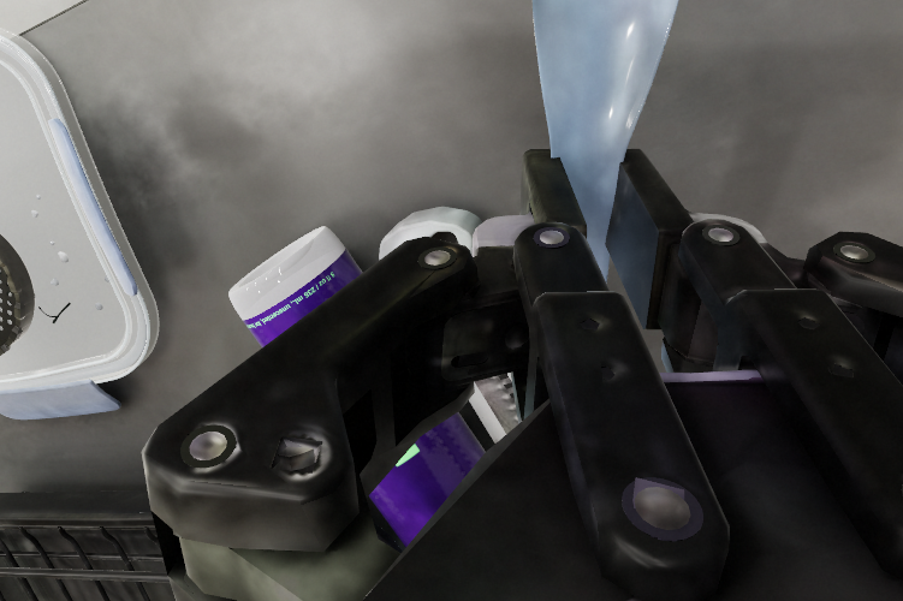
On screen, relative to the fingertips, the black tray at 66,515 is lower.
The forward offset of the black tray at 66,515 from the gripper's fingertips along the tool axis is 10.2 cm.
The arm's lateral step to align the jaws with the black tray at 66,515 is 19.8 cm to the left.
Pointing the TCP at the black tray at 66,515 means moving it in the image down.
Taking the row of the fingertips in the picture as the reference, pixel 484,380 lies below it.
